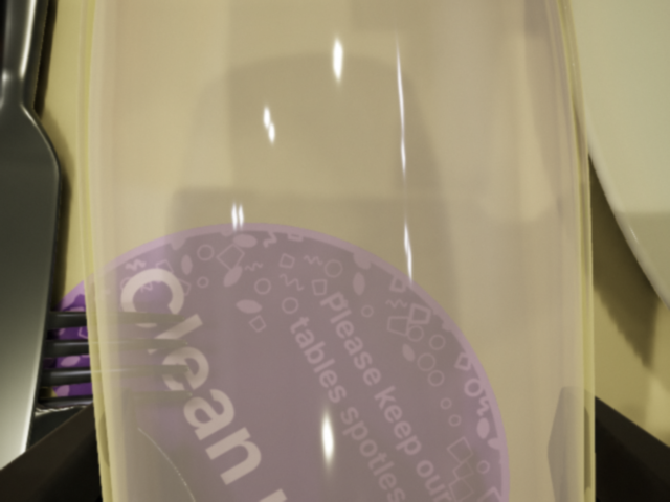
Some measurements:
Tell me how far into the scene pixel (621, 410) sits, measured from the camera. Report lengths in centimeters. Maybe 18.2 cm.
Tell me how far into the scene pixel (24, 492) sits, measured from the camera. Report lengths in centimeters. Maybe 7.8 cm.
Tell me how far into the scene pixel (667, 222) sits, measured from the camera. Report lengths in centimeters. Maybe 15.7 cm.
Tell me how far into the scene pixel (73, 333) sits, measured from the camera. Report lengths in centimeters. Maybe 17.9 cm.
